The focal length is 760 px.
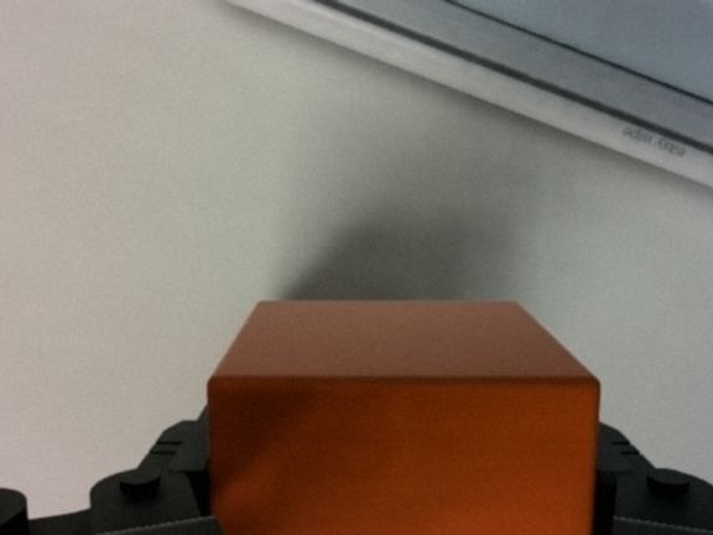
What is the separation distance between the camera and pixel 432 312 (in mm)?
133

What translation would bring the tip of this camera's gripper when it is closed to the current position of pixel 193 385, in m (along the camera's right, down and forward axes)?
(-0.057, 0.004, 0.104)

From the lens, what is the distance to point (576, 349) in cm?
23.8

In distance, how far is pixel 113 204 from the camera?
23.2 cm

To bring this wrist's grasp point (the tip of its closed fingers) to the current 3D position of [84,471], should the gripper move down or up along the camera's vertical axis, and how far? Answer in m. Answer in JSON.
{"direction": "down", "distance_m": 0.032}

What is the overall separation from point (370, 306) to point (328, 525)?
48 mm

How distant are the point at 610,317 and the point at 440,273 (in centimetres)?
5.5

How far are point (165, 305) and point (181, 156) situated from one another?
0.046m

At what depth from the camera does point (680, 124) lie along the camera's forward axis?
0.212 metres

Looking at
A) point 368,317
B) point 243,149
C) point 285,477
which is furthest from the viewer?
point 243,149

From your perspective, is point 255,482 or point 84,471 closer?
point 255,482

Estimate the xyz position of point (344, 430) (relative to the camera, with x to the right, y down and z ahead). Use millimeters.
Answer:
(-1, 21, 96)

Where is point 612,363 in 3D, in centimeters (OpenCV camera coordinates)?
(8.0, 3.0, 23.9)

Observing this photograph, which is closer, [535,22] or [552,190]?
[535,22]

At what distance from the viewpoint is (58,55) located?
225mm

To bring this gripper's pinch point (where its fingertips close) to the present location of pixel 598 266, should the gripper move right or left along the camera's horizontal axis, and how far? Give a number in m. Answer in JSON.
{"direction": "right", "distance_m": 0.069}

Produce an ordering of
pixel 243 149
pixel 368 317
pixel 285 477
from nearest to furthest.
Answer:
pixel 285 477 < pixel 368 317 < pixel 243 149

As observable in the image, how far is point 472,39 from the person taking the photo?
20.8cm

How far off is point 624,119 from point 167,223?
137mm

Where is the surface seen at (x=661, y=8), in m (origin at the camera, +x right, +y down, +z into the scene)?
(0.084, -0.071, 0.209)

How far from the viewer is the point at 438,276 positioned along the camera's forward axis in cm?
23.5

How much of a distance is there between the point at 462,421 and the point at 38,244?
0.585 feet

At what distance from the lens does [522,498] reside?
98mm

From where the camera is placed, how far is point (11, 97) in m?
0.227

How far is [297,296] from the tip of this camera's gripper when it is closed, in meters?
0.105

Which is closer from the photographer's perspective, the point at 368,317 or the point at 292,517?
the point at 292,517

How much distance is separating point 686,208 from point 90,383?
192 millimetres
